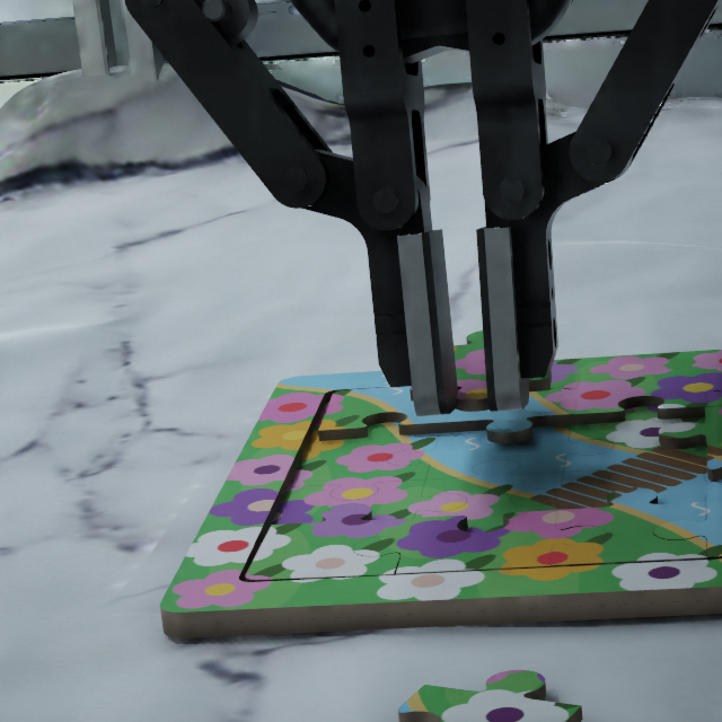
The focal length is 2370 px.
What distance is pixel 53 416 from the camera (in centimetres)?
60.2

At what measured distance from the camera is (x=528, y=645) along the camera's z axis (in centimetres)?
43.5

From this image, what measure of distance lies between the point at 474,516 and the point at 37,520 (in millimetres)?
102

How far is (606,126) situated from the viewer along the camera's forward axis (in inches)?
18.56

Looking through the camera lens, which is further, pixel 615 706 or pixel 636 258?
pixel 636 258

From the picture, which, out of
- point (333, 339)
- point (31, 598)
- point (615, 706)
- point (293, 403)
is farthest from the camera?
point (333, 339)

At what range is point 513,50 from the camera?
46.8 centimetres

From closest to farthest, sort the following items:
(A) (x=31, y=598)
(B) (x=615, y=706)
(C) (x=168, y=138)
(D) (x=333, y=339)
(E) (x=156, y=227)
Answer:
(B) (x=615, y=706) → (A) (x=31, y=598) → (D) (x=333, y=339) → (E) (x=156, y=227) → (C) (x=168, y=138)

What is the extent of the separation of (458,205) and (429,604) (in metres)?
0.34

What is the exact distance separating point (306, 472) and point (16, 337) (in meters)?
0.16

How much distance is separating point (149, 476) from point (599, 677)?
0.532 ft

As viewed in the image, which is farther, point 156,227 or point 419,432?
point 156,227

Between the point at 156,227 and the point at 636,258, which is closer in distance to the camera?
the point at 636,258

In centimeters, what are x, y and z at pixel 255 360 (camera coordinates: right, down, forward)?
(-2.8, 0.0, 63.0)

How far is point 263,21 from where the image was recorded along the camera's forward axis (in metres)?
0.92

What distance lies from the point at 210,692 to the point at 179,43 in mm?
137

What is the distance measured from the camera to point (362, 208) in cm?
48.1

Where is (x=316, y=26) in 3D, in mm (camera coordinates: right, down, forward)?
(-9, -68, 483)

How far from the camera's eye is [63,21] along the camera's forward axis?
0.94 metres

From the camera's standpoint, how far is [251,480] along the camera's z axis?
52.0 centimetres

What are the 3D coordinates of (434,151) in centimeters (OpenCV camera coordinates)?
(2.7, -7.6, 86.1)

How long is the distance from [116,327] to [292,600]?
23.3 cm

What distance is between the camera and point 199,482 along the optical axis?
0.54 m
